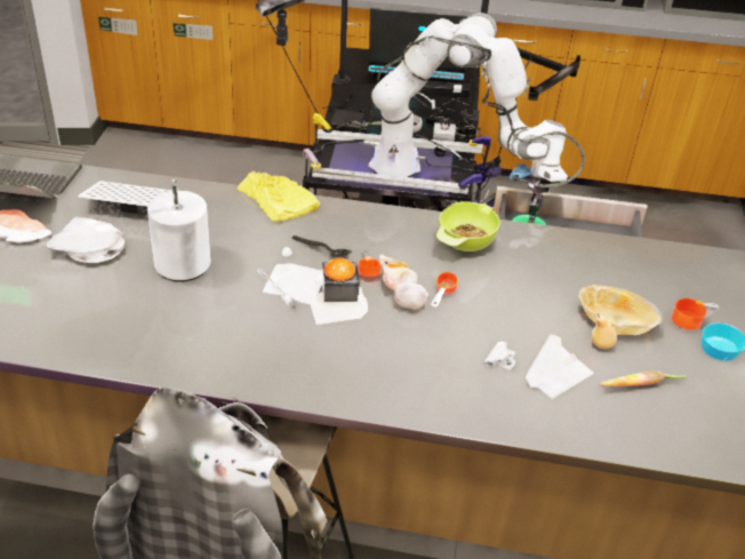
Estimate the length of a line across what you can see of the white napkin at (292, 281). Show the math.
Real span ≈ 15.9 cm
Opposite edges: (269, 276), (319, 288)
Span in the image = √((319 − 269)² + (288 − 276)²) = 51 px
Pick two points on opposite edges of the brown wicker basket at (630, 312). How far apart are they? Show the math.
Real span ≈ 22.9 cm
Opposite edges: (580, 289), (651, 327)
Span in the image = √((651 − 580)² + (327 − 289)²) = 81 px
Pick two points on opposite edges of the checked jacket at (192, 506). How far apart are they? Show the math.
Real span ≈ 62.3 cm
Opposite edges: (106, 476), (320, 551)
Span in the image = √((320 − 106)² + (551 − 476)²) = 227 px
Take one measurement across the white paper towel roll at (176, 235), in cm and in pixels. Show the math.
Real span ≈ 16.7 cm
Opposite edges: (151, 238), (207, 232)
Span in the image = √((207 − 151)² + (238 − 232)²) = 56 px
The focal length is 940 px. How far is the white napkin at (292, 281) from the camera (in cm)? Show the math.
Depth = focal length × real span ÷ span in the image = 940 × 15.9 ÷ 51 = 293.1 cm
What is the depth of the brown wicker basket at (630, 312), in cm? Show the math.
Depth = focal length × real span ÷ span in the image = 940 × 22.9 ÷ 81 = 265.8 cm
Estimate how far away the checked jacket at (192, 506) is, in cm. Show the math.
Depth = focal length × real span ÷ span in the image = 940 × 62.3 ÷ 227 = 258.0 cm
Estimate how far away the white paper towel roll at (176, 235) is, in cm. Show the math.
Depth = focal length × real span ÷ span in the image = 940 × 16.7 ÷ 56 = 280.3 cm
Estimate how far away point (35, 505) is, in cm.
332.5
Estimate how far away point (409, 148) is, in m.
3.313
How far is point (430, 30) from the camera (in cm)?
295.8
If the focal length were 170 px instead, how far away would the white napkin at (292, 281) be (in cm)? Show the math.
Depth = focal length × real span ÷ span in the image = 170 × 15.9 ÷ 51 = 53.0 cm
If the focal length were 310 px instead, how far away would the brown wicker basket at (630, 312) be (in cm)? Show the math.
Depth = focal length × real span ÷ span in the image = 310 × 22.9 ÷ 81 = 87.6 cm
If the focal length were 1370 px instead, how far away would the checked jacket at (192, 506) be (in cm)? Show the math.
Depth = focal length × real span ÷ span in the image = 1370 × 62.3 ÷ 227 = 376.0 cm
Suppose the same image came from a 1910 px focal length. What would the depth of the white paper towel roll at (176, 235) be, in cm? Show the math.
Depth = focal length × real span ÷ span in the image = 1910 × 16.7 ÷ 56 = 569.6 cm
